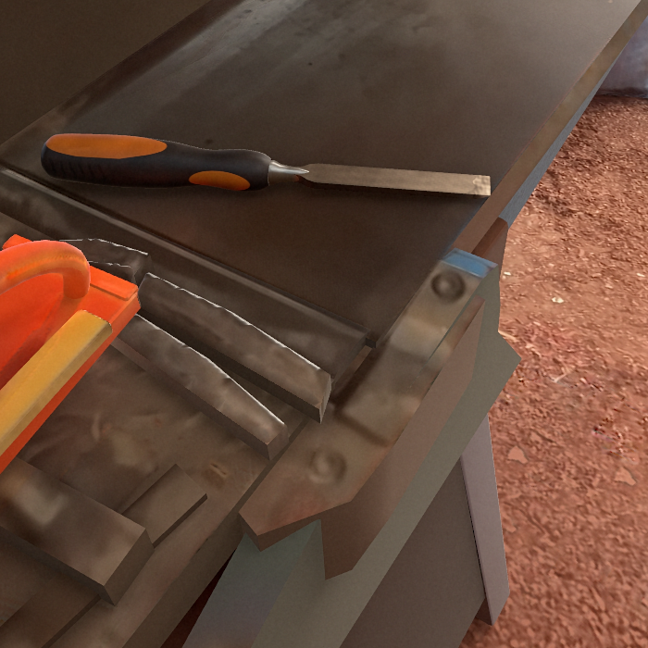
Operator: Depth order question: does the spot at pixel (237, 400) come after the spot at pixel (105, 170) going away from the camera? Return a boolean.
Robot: false
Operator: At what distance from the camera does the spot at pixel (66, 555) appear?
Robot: 0.329 m
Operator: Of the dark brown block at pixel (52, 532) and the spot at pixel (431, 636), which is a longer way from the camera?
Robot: the spot at pixel (431, 636)
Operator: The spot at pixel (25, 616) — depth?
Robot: 0.329 m
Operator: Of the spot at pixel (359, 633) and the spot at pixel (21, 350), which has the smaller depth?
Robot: the spot at pixel (21, 350)
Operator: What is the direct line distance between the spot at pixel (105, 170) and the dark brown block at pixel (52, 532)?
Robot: 0.238 m
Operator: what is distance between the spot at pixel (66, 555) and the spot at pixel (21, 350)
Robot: 0.102 m
